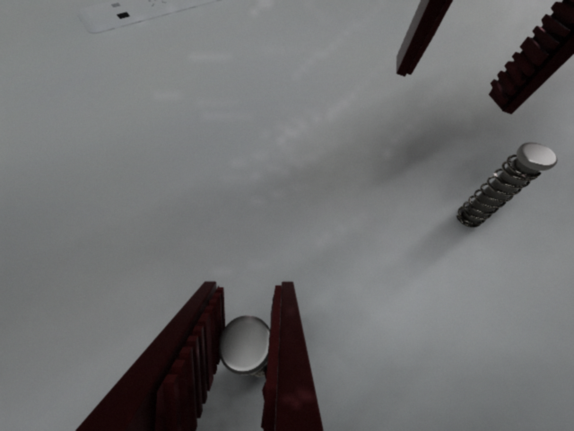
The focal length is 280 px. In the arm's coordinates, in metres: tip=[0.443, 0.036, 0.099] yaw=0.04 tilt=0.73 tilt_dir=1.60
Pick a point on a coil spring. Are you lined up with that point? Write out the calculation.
Coil spring: at (534, 176)
Where the gripper would land if it went straight down: (261, 340)
Offset right in the picture ≈ 0.135 m
Offset up in the picture ≈ 0.068 m
Picture right, in the arm's axes = (cos(yaw), sin(yaw)) = (cos(0.04), sin(0.04)) = (0.999, 0.040)
Picture up, in the arm's axes = (-sin(yaw), cos(yaw)) = (-0.040, 0.999)
Move = offset right · picture right + offset up · picture up = 0.135 · (0.999, 0.040) + 0.068 · (-0.040, 0.999) = (0.132, 0.073) m
New position = tip + move = (0.443, 0.036) + (0.132, 0.073) = (0.575, 0.109) m
Length of the move = √(0.132² + 0.073²) = 0.151 m
Lined up (within 0.02 m)? 0.151 ≥ 0.02, so no
